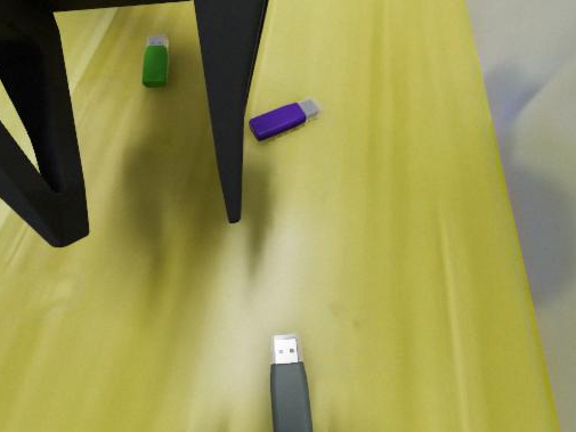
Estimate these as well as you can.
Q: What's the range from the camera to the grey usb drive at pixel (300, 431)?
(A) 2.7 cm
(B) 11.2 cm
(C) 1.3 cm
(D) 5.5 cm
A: (B) 11.2 cm
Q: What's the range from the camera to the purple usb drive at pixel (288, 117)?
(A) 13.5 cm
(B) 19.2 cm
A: (B) 19.2 cm
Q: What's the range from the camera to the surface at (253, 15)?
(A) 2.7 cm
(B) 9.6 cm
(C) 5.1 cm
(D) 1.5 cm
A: (C) 5.1 cm
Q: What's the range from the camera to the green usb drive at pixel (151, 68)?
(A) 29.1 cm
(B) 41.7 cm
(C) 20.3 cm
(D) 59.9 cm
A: (C) 20.3 cm
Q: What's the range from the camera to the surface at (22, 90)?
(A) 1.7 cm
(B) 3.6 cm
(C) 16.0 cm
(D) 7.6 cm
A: (D) 7.6 cm
